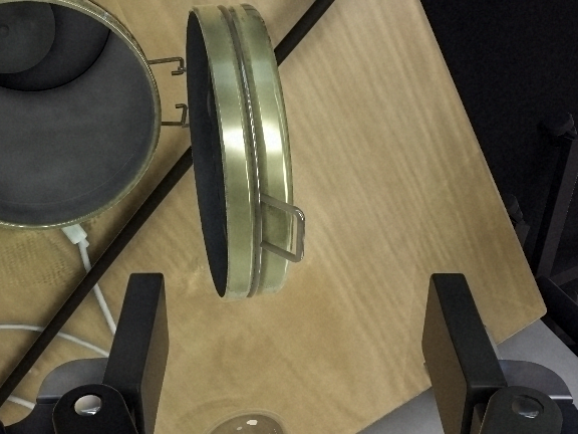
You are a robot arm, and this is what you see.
How far is the black power cable near (154, 202) away from pixel (482, 113) in m? 1.10
What is the distance between the camera and the black power cable near (154, 202) in m? 0.46
From this vantage point, how far off is the metal canister near (69, 154) in m? 0.35
Estimate the camera's range to pixel (468, 425). Give it in m. 0.14
Camera distance of pixel (50, 178) in m? 0.33
I need the actual distance from pixel (468, 425) to the metal canister near (69, 154), not the on-screen one. Give it in m. 0.25
What depth would a depth sensor at the camera report for pixel (222, 218) in m? 0.28
